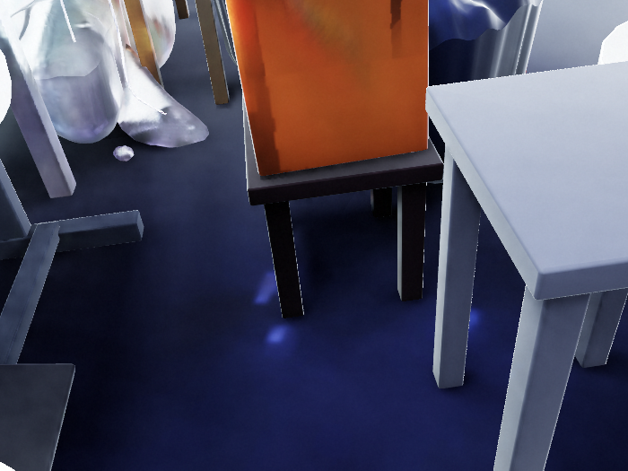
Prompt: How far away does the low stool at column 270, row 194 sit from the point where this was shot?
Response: approx. 83.8 centimetres

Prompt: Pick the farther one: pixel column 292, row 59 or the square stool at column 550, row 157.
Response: pixel column 292, row 59

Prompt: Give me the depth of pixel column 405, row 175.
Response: approx. 84.4 centimetres

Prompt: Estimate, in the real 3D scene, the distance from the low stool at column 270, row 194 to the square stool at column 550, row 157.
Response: approx. 41.0 centimetres

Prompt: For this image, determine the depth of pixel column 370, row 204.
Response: approx. 124.4 centimetres

